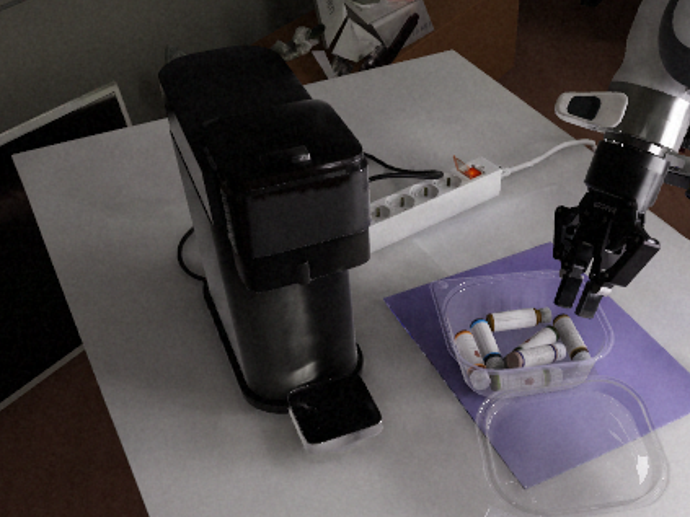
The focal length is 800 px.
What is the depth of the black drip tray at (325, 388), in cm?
83.2
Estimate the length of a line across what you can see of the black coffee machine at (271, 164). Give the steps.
True size: about 35.7 cm
Edge pixels: (247, 45), (317, 381)
Apparent size = sqrt((317 - 247)^2 + (381 - 45)^2) = 343 px
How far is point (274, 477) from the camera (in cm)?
81.7
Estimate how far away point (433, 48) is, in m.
2.209
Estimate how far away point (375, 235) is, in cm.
107.1
